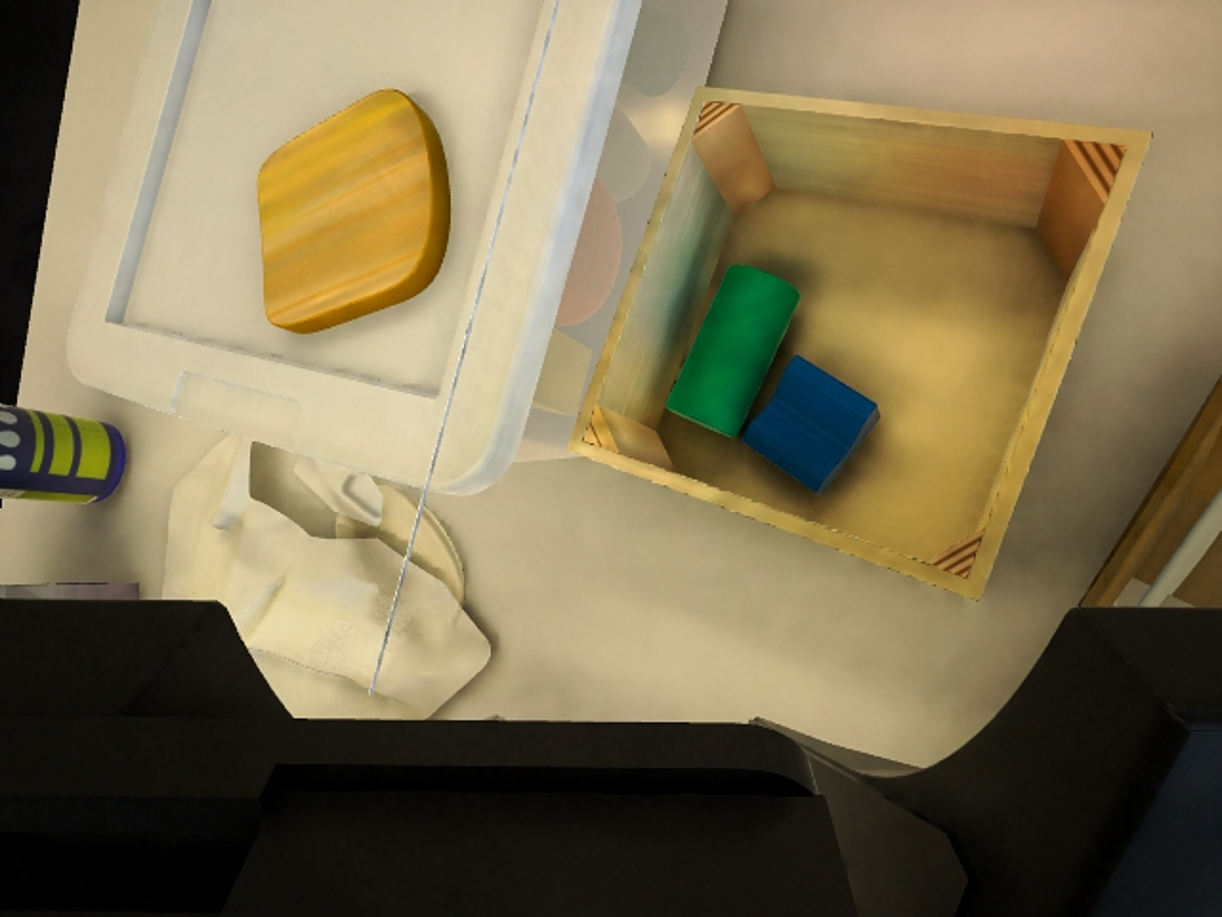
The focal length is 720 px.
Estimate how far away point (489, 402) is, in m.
0.189
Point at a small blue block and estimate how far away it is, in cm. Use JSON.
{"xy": [810, 411], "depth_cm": 25.3}
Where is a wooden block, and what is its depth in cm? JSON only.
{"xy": [338, 255], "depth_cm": 21.5}
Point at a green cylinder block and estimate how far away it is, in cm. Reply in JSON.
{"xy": [749, 321], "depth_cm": 25.5}
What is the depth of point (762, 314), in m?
0.255
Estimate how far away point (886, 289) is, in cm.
26.5
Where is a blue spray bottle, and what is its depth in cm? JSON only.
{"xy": [50, 463], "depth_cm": 39.7}
